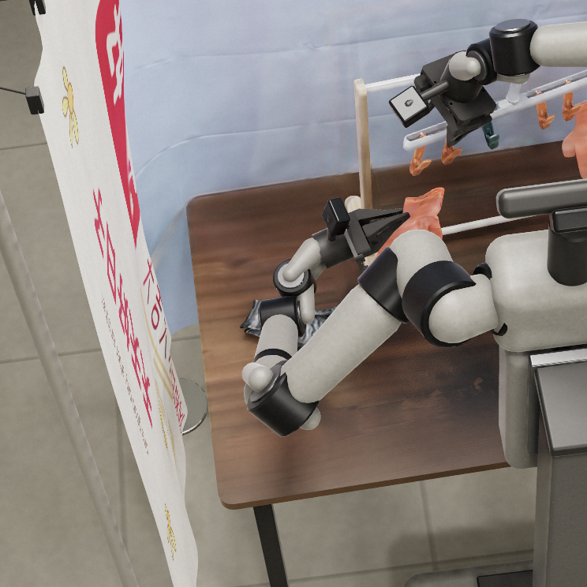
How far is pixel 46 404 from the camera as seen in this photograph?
149.68 inches

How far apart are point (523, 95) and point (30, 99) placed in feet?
3.472

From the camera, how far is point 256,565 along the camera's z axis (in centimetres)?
354.0

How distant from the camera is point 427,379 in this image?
287.8 centimetres

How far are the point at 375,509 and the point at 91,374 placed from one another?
68.6 centimetres

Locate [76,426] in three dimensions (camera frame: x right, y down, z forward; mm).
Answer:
(-273, 167, 2285)

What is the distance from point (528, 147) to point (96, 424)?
115.2 cm

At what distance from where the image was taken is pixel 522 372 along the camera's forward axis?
2340 mm

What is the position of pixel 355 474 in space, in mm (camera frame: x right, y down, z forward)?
(95, 278, 2789)

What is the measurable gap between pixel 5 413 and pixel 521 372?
1717mm

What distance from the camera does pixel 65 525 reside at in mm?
3630

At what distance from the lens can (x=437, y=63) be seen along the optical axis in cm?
253.5

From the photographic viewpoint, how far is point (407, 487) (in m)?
3.611

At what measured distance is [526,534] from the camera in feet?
11.574

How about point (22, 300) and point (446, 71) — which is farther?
point (446, 71)

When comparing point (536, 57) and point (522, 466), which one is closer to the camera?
point (536, 57)

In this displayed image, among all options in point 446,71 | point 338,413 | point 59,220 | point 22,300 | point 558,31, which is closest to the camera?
point 22,300
